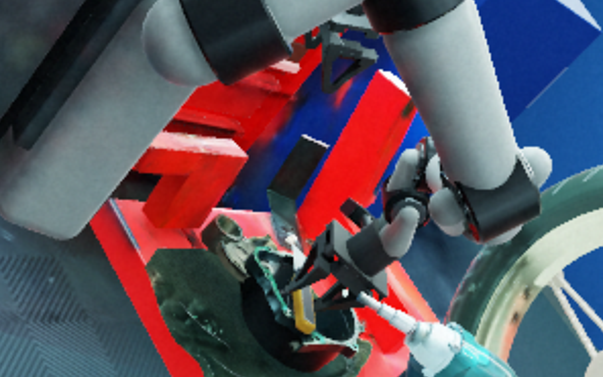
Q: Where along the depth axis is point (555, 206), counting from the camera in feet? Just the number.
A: 4.8
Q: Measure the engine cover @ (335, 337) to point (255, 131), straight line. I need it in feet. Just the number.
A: 4.3
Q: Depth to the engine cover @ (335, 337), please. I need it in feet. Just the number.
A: 4.9
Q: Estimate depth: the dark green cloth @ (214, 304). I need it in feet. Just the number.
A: 4.7
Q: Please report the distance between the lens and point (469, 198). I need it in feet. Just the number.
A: 3.2
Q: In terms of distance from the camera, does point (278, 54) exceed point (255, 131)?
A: no
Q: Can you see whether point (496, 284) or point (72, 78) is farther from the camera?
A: point (496, 284)
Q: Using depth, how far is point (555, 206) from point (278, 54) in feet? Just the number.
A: 2.3
